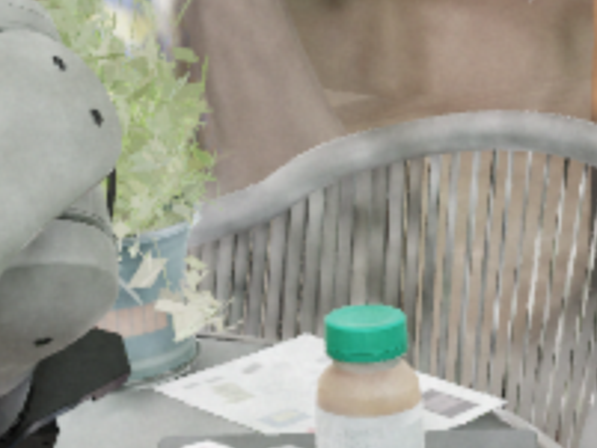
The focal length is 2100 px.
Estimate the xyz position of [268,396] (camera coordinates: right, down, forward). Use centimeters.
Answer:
(-2.1, 12.2, 147.7)

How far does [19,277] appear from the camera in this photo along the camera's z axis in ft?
1.971

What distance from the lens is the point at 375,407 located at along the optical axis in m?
1.004

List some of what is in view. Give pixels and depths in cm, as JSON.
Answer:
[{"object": "chair", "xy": [313, 215], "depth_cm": 203.1}]

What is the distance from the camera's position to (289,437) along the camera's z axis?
1.335 meters

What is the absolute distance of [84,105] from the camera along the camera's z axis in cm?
61.4

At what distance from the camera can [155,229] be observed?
1.524 m

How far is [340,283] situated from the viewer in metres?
2.055

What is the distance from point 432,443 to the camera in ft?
4.306

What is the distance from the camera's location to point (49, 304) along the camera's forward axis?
611 mm
